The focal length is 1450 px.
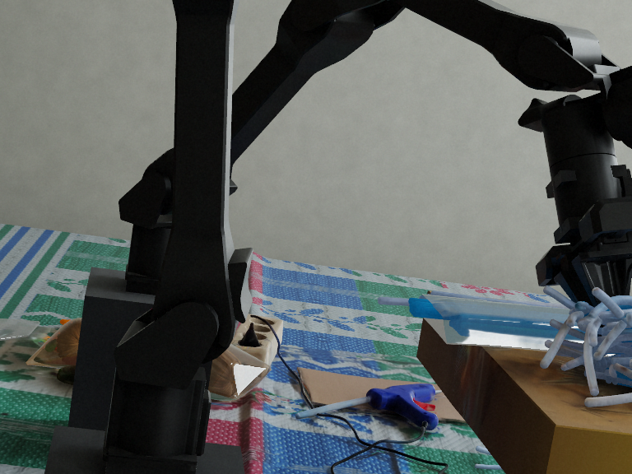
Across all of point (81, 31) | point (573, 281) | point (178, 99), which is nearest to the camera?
point (178, 99)

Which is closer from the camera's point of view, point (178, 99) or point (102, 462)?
point (178, 99)

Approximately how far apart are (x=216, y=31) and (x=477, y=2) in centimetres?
39.4

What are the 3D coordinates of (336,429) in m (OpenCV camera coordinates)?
(0.025, 0.238, 1.784)

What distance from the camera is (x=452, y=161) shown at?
2.827 metres

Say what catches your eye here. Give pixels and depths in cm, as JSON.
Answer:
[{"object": "blue hot glue gun", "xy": [400, 401], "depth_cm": 186.3}, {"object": "white glue stick", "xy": [327, 410], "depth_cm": 182.8}, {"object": "black power cord", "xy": [349, 424], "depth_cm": 177.0}]

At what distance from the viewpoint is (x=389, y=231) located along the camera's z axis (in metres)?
2.841

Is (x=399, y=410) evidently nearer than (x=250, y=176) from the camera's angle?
Yes

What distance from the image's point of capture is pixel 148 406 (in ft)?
3.238

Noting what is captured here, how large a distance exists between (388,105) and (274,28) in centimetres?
26.6

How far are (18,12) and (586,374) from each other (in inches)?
72.48

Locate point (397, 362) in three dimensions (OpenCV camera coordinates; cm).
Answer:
(12.2, 18.6, 215.2)

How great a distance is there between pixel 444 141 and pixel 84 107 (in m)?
0.695

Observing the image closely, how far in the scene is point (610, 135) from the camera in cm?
122.5

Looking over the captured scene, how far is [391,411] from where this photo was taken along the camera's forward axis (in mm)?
1877

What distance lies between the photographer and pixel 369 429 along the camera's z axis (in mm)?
1805

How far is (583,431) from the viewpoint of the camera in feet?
3.269

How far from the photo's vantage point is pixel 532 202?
9.383 feet
